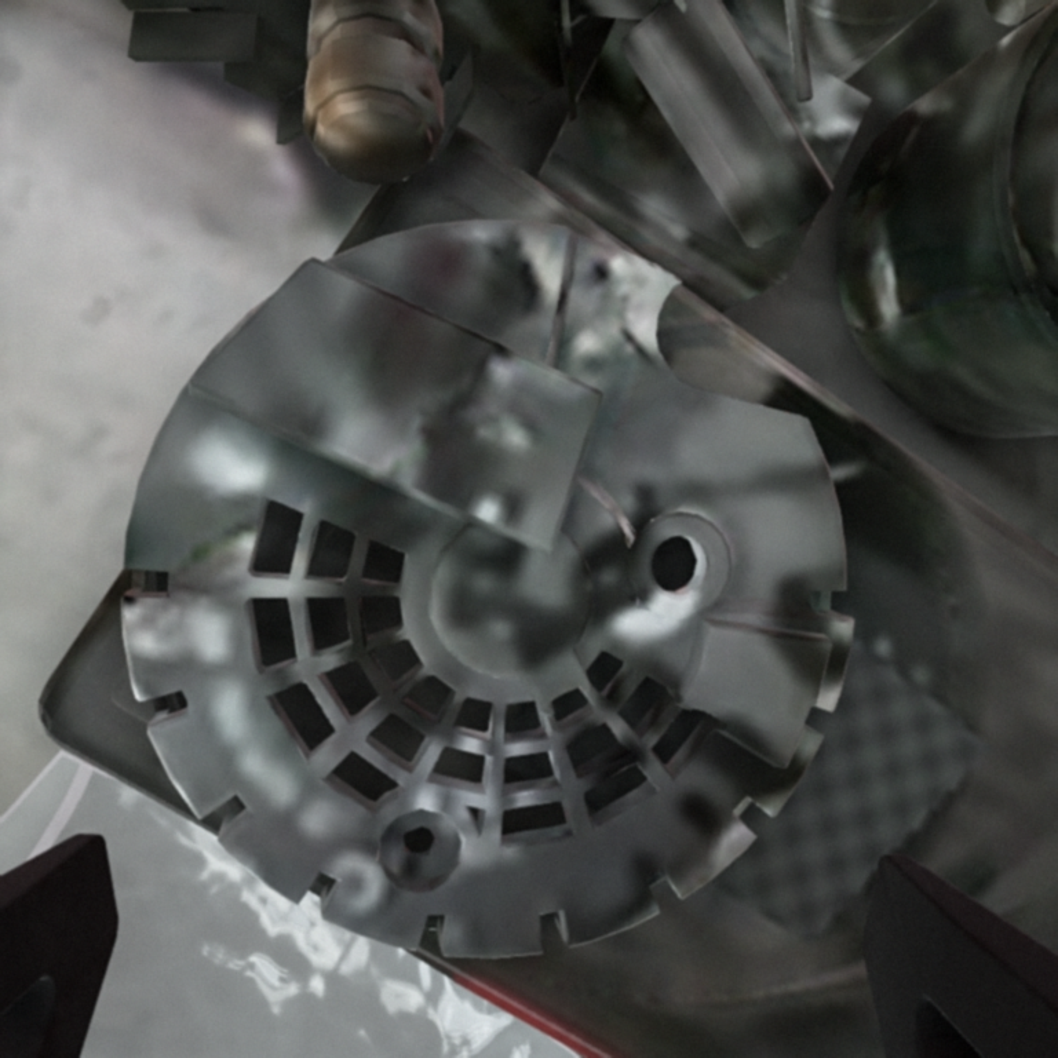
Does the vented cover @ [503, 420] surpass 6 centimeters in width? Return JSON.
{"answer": true}
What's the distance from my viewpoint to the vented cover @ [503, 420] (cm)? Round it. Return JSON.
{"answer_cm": 14}
